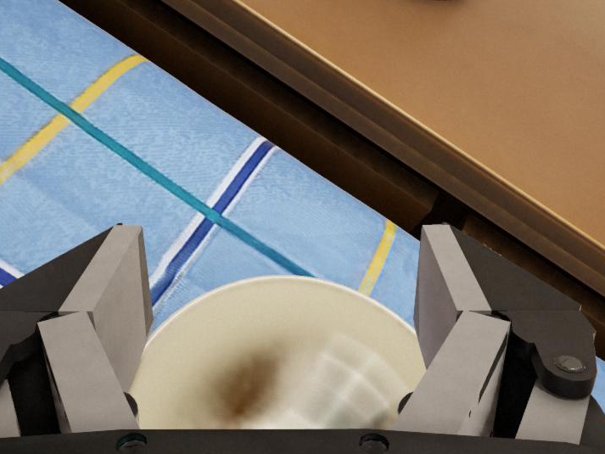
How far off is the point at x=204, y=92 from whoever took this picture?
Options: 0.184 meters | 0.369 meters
0.369 meters
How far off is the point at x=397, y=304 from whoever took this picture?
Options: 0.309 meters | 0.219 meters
0.309 meters
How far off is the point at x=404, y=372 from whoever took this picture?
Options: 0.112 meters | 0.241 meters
0.241 meters
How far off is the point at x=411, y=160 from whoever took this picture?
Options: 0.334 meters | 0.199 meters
0.334 meters
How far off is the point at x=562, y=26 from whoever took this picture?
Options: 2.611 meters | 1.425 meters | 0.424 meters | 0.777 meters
0.424 meters
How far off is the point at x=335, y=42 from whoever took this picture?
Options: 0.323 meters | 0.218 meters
0.323 meters
